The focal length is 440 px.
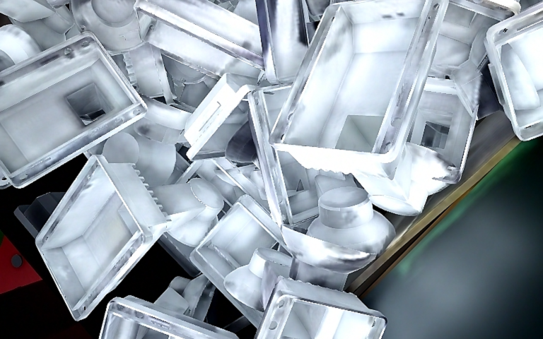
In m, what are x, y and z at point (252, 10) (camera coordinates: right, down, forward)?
(-0.019, -0.158, 0.432)

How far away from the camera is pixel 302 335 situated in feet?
1.23

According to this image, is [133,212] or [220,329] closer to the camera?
[133,212]

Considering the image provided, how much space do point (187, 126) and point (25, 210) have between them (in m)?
0.21

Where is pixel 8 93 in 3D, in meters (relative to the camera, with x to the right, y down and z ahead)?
(-0.237, -0.068, 0.391)

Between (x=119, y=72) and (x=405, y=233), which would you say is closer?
(x=405, y=233)

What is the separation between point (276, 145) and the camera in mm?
310

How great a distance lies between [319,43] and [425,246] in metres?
0.19

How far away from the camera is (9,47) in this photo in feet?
1.40

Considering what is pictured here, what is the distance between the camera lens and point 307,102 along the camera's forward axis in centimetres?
32.5

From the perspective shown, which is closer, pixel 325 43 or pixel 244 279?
pixel 325 43

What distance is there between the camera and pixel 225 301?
593mm

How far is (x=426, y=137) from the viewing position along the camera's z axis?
52.9 centimetres

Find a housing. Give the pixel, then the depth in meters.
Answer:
(336,88), 0.353 meters

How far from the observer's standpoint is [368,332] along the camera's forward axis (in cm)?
33.8

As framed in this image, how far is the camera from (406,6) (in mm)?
319

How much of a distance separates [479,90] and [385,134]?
13.0 centimetres

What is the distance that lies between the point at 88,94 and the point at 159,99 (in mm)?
80
